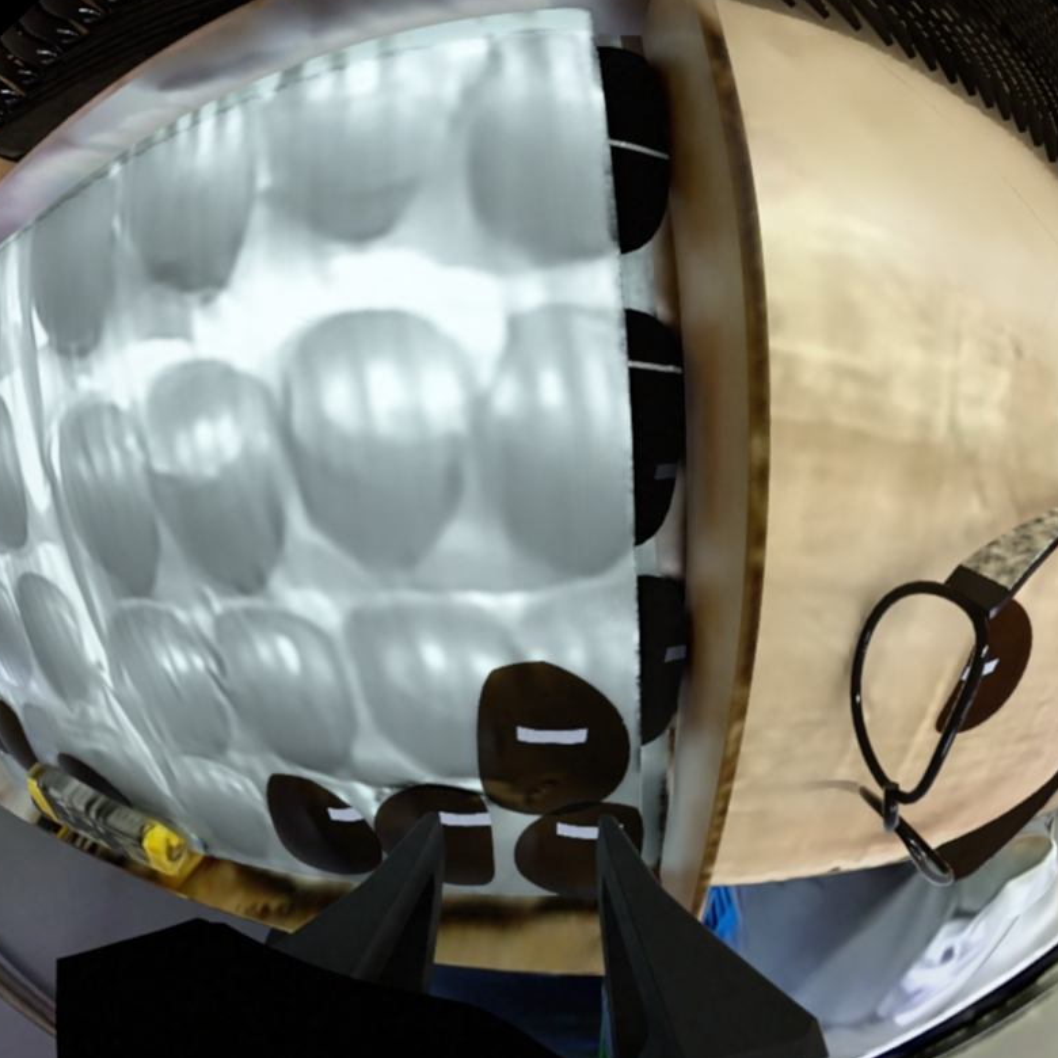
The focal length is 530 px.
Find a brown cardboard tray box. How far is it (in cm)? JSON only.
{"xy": [726, 602], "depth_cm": 10.3}
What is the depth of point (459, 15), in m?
0.07
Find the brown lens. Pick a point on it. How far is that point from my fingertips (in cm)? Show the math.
Where the fingertips would meet: at (519, 832), depth ≈ 11.8 cm
Brown lens: at (571, 726), depth ≈ 14.0 cm
Forward = object depth - fingertip depth = 14.0 - 11.8 = 2.2 cm
Right of the fingertips ≈ 1.3 cm
Down from the fingertips ≈ -2.1 cm
Distance = √(forward² + right² + down²) = √(2.2² + 1.3² + (-2.1)²) = 3.3 cm
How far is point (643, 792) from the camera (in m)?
0.17
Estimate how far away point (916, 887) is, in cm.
20.0
